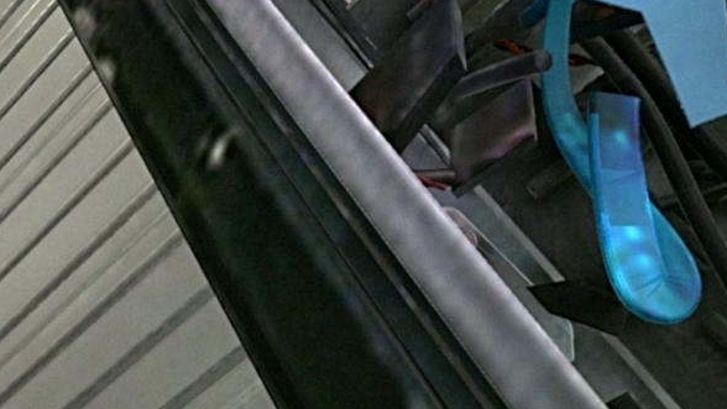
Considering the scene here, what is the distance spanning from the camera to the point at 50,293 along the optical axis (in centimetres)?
36.3

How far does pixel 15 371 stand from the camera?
1.128 ft

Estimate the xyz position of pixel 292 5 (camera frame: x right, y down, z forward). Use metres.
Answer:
(-0.030, -0.075, 0.208)

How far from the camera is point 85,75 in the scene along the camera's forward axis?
15.40 inches

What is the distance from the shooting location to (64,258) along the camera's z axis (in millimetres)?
349

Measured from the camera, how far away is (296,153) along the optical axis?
0.103m

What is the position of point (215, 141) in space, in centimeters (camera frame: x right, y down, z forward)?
(-3.1, -1.3, 10.7)

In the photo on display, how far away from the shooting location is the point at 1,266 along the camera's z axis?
37.0 centimetres

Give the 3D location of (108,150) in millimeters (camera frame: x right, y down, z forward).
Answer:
(-178, -37, 355)

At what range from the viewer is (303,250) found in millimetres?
96

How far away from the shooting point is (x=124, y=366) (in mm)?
329

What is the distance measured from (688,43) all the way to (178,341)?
11.14 inches

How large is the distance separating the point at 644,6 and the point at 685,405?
8.7 cm

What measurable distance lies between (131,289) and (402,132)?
0.853 feet

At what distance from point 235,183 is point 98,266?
281 millimetres

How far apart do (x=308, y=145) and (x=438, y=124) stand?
7.0cm

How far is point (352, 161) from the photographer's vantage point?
9.7 centimetres
